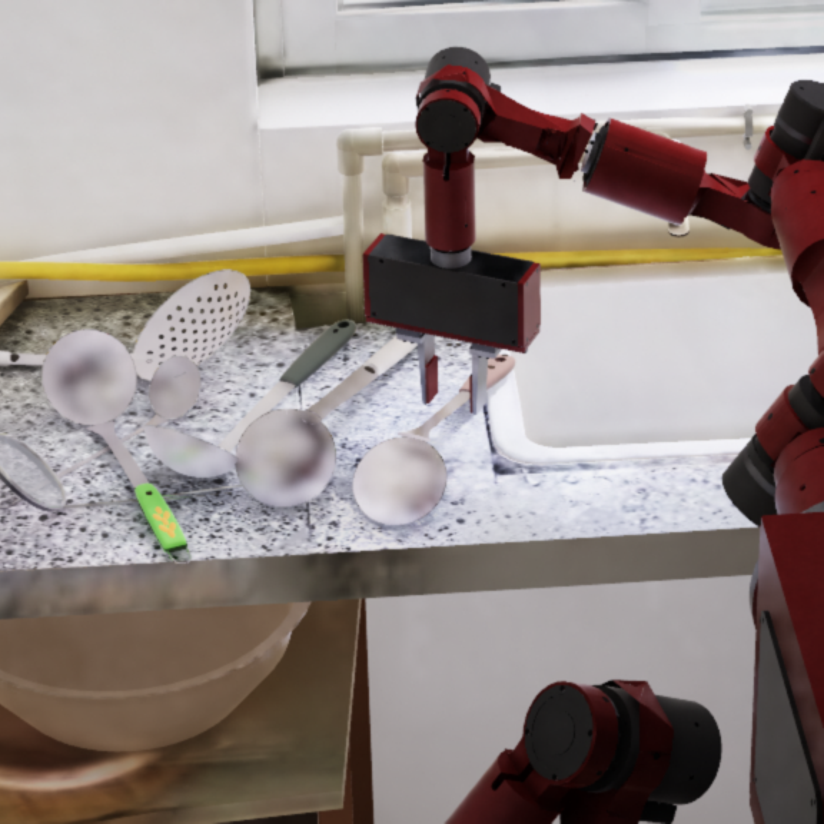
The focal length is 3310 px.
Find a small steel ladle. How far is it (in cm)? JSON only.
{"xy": [169, 398], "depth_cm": 320.0}
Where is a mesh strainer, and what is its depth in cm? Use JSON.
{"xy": [26, 464], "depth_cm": 309.0}
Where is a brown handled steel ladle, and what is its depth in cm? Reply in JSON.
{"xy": [401, 465], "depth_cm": 301.3}
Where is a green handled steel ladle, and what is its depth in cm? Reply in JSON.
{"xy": [75, 386], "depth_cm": 319.7}
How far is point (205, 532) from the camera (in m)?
3.02
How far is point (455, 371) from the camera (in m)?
3.23
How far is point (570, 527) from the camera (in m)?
3.00
